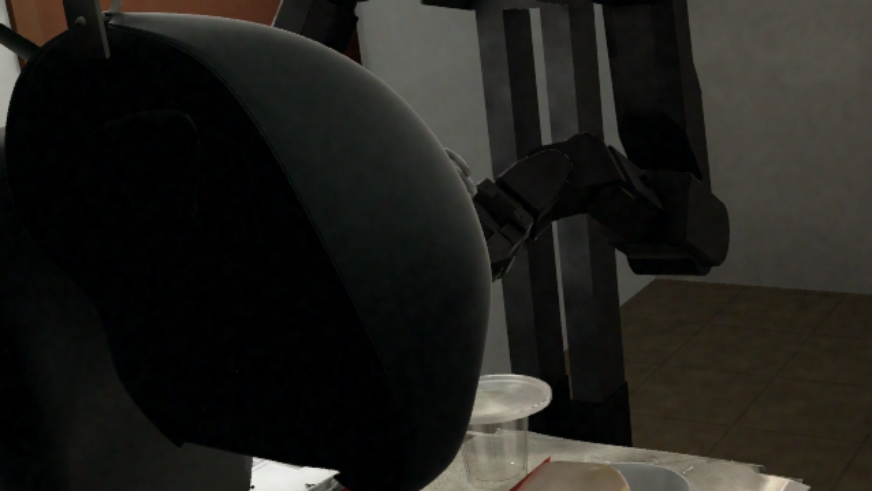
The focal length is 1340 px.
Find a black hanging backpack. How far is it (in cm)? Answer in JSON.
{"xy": [301, 272], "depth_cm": 93.0}
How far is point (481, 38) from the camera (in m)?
1.728
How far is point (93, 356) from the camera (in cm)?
82.8
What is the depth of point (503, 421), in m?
1.219
